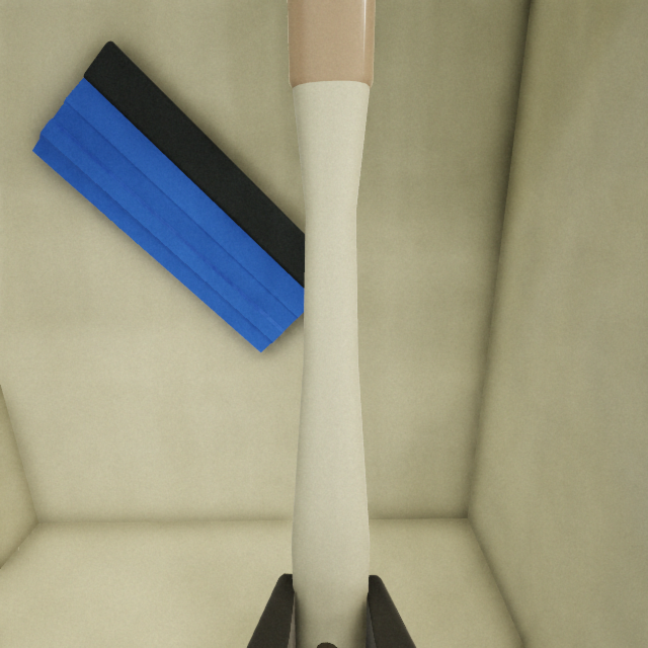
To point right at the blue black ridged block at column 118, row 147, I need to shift 65 mm left and 90 mm up.
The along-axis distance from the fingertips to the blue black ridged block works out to 79 mm.
